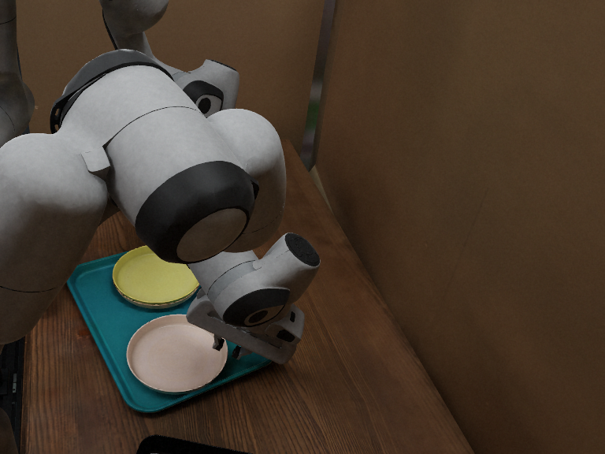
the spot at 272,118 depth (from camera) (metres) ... 1.78
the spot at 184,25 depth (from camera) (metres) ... 1.52
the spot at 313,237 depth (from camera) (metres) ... 1.47
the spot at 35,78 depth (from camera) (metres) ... 1.49
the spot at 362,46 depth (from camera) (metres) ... 1.42
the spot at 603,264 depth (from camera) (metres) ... 0.76
